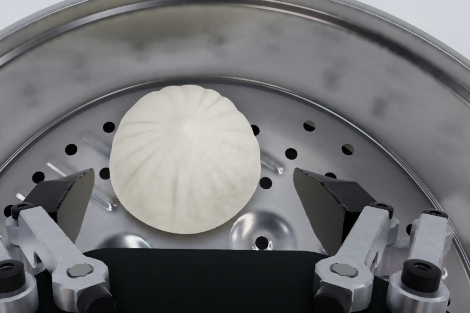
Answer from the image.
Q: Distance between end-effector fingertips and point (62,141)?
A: Approximately 89 mm.
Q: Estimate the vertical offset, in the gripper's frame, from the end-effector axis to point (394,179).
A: 19 mm down.
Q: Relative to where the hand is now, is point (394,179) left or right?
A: Right.
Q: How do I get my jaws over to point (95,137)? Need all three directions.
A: 54 mm to the left, 1 mm up, 52 mm forward.
